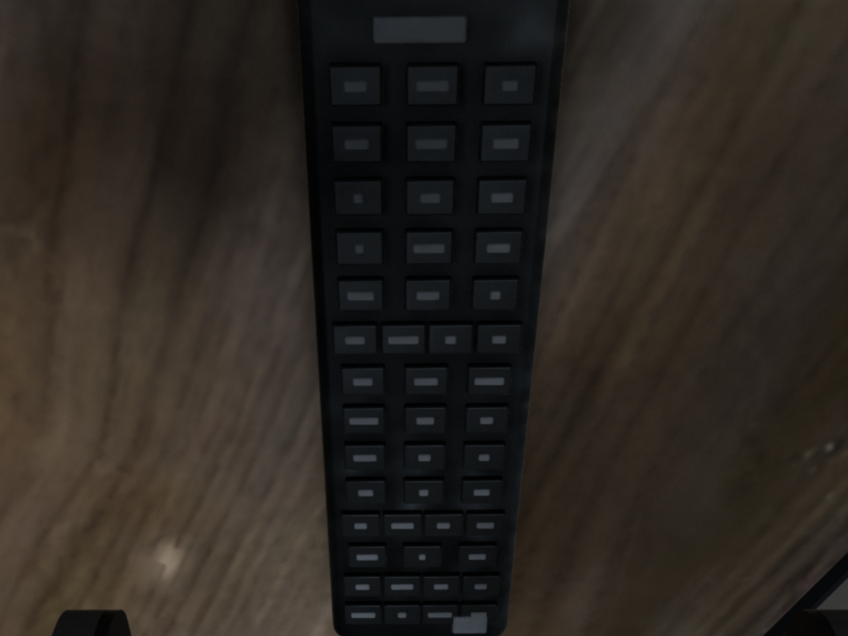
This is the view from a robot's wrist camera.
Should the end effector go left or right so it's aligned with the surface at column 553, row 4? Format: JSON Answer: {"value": "right"}
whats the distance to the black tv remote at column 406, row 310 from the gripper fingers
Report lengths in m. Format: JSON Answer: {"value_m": 0.057}
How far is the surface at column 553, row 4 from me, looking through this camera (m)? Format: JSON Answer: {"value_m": 0.130}
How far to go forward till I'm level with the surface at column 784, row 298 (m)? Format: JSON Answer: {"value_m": 0.074}
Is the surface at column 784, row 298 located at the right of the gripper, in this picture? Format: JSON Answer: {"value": true}
